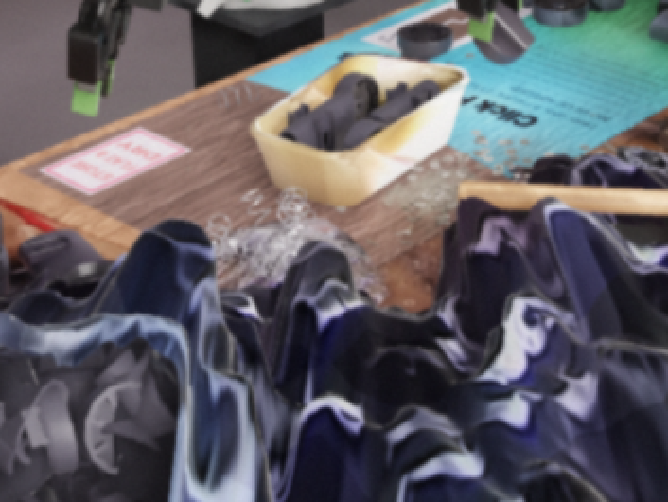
how far point 127,364 from point 661,161
Give it in meters. Use a full sentence.
Answer:
The vector from point 127,364 to point 661,161 has a length of 0.60m.
Compute the depth of point 210,169 in camera coordinates. Give it in meters. Use a full sentence.
Answer:
Relative to the camera, point 210,169 sits at a depth of 1.71m.
Now find how far point 593,338 is from point 619,71. Give it in meters. Tell me briefly.
Answer:
Measured point to point, point 619,71 and point 593,338 are 0.64m apart.
Point 538,495: less than 0.87m from camera? Return a boolean.
Answer:
False
How far does point 593,338 lie from the point of view of this shot? Give it in meters. Tell me briefly.
Answer:
From the viewpoint of this photo, point 593,338 is 1.33m away.
camera to point 127,364 distance pls
Give it in meters. Tell me briefly.
Answer:
Point 127,364 appears at a camera distance of 1.15m.
Find the depth of point 402,158. Give it in meters. Tell me briefly.
Answer:
The depth at point 402,158 is 1.68m.
